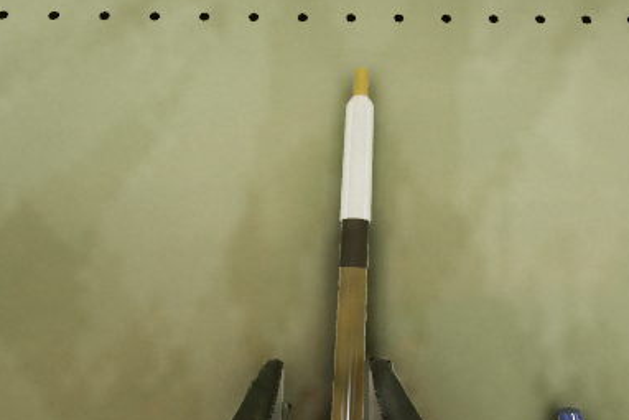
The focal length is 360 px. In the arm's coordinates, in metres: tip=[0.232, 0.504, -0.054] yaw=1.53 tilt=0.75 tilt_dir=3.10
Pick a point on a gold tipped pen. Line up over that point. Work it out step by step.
Gold tipped pen: at (351, 216)
Spot straight below the gripper: (326, 363)
Offset right in the image ≈ 0.008 m
Offset up in the image ≈ 0.043 m
Image right, in the arm's axes = (cos(yaw), sin(yaw)) = (cos(1.53), sin(1.53)) = (0.041, 0.999)
Image up, in the arm's axes = (-sin(yaw), cos(yaw)) = (-0.999, 0.041)
Move = offset right × image right + offset up × image up = 0.008 × (0.041, 0.999) + 0.043 × (-0.999, 0.041) = (-0.043, 0.010) m
New position = tip + move = (0.232, 0.504) + (-0.043, 0.010) = (0.189, 0.514) m
Length of the move = √((-0.043)² + 0.010²) = 0.044 m
Lined up already (within 0.02 m)? 0.044 ≥ 0.02, so no
